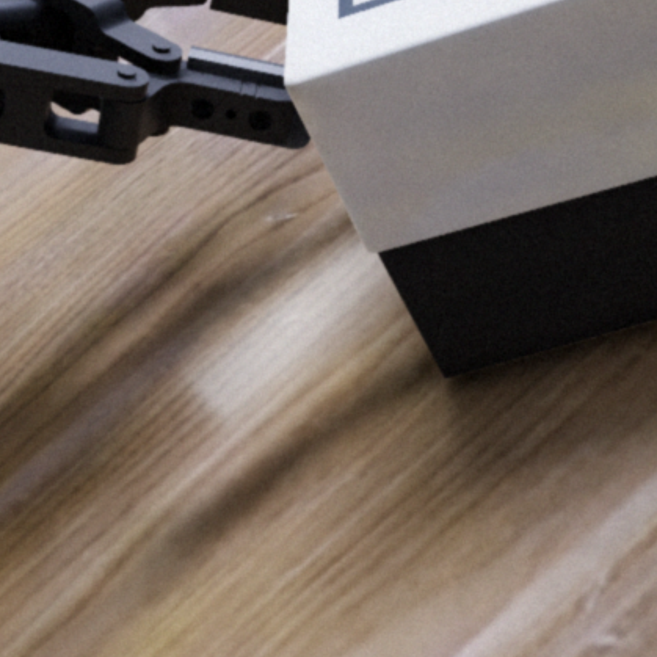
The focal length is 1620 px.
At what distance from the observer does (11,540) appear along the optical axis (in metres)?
0.505

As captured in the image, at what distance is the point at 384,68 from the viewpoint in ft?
1.279

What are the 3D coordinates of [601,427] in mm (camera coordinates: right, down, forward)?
(73, 26, 435)

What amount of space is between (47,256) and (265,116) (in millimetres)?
191

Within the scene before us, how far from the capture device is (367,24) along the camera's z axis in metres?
0.399

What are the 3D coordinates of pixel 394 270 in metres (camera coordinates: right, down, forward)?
(0.018, -0.016, 0.438)

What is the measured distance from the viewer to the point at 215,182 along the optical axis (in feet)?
1.945

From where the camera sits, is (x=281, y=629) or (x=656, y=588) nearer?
(x=656, y=588)

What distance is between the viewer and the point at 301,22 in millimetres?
411

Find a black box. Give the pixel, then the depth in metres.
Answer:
(504,292), 0.443 metres

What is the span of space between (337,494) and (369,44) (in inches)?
5.29

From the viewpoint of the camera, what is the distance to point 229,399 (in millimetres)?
507

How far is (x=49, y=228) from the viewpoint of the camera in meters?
0.620

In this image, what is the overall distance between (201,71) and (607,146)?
112 mm

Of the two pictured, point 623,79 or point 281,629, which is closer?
point 623,79

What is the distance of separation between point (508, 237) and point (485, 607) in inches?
3.78

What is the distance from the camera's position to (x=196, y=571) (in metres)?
0.462
